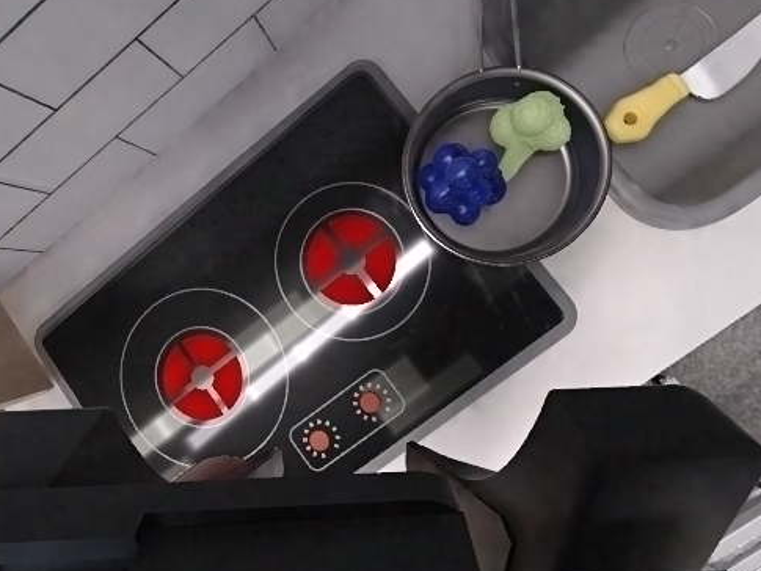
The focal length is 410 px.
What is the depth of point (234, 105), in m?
0.253
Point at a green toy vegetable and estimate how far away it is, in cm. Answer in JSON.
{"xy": [517, 126], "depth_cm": 20.0}
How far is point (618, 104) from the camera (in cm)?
27.1
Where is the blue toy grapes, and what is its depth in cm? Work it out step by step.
Location: (451, 170)
Opposite edges: (428, 208), (495, 152)
Span in the image = √((495 - 428)² + (208 - 152)²) = 87 px
Real span ≈ 4.3 cm
Distance = focal length × real span / span in the image = 410 × 4.3 / 87 = 20.3 cm
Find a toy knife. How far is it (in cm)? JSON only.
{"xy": [716, 76], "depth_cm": 27.0}
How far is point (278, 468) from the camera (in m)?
0.144
